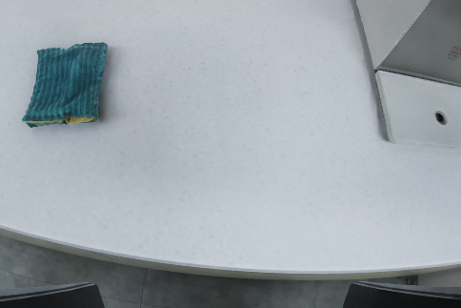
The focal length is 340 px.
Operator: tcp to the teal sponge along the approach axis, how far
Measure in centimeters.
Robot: Something like 25.0cm.
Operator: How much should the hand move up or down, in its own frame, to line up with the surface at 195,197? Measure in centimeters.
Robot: You'd move 10.4cm down.
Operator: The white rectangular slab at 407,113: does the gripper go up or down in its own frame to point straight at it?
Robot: You'd move down.
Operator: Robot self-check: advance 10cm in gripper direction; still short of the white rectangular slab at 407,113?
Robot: yes
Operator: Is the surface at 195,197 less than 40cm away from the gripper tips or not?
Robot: yes
